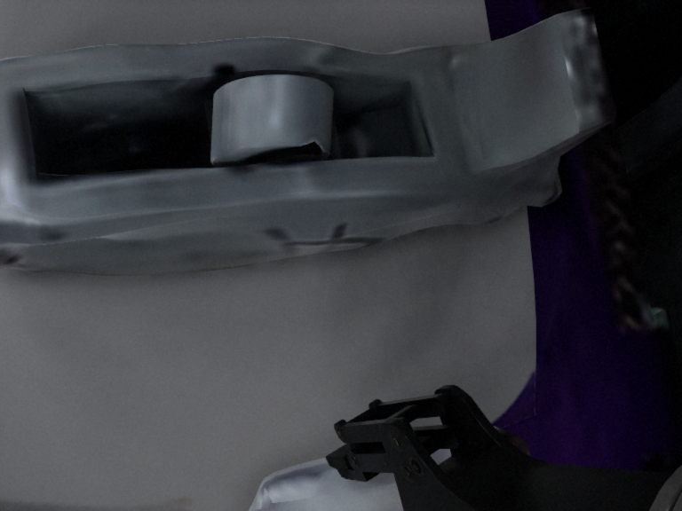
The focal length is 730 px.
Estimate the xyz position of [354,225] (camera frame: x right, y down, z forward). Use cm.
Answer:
(0.5, -1.1, 27.7)

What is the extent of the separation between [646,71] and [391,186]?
17.97 inches

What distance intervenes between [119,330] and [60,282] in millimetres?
32

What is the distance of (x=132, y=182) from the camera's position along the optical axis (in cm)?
22.5

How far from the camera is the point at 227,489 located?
302mm

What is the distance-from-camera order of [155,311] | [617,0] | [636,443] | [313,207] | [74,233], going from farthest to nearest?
1. [617,0]
2. [636,443]
3. [155,311]
4. [313,207]
5. [74,233]

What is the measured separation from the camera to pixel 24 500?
290mm

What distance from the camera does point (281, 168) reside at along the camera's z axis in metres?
0.239

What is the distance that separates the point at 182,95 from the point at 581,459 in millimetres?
228

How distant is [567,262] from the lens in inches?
12.98

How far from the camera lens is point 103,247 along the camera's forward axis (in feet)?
0.910

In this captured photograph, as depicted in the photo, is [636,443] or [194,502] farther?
[636,443]

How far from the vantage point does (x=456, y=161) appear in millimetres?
271

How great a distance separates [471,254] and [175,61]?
15.6 centimetres

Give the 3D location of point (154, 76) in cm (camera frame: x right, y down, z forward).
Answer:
(-6.0, -5.8, 23.2)

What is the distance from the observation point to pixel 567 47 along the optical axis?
238 mm

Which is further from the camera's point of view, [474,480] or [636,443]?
[636,443]
